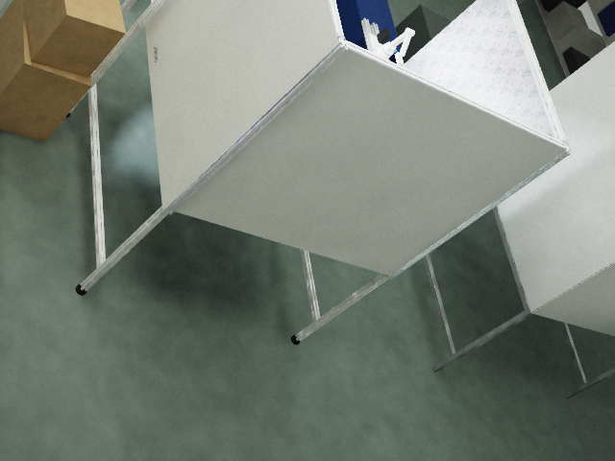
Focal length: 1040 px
Please report the distance between the lens and the point at (343, 408). Answer: 5.2 metres
Calculate the distance from the point at (101, 29) to the point at (163, 402). Answer: 1.6 metres
Is the point at (249, 145) nearer the camera than the point at (163, 402), or is it the reverse? Answer: the point at (249, 145)
From where this photo was taken, how far away is the point at (101, 29)? Answer: 4.3 metres
Does the point at (184, 194) lie beyond 5.3 metres of the camera? True or false? Answer: false
